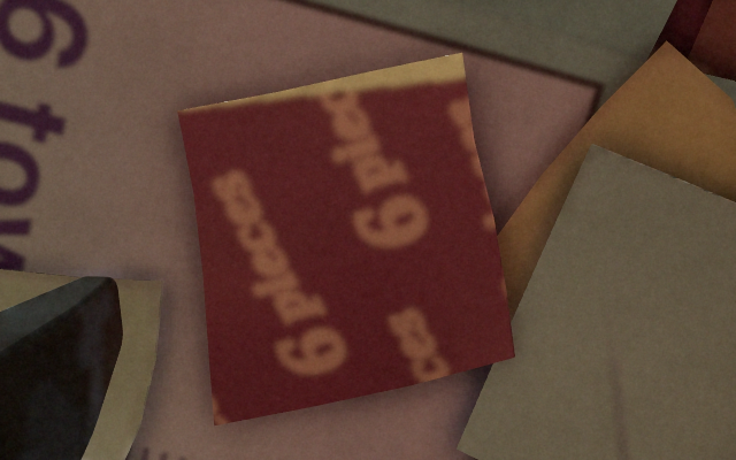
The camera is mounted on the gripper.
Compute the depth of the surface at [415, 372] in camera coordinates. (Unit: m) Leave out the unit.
0.204
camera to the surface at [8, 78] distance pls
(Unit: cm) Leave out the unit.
19.5
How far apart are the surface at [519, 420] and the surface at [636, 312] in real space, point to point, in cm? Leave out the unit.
4.1
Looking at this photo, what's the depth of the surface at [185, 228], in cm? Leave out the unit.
20.4
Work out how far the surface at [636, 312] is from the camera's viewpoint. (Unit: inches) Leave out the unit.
7.8
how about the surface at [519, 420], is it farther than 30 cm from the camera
nope
